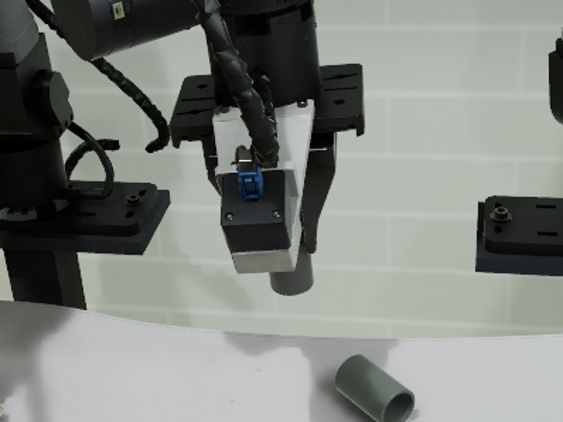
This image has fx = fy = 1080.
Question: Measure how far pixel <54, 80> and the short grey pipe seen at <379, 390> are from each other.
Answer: approx. 13.6 in

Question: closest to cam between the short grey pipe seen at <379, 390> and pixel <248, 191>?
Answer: pixel <248, 191>

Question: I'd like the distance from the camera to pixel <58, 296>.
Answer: approx. 35.1 in

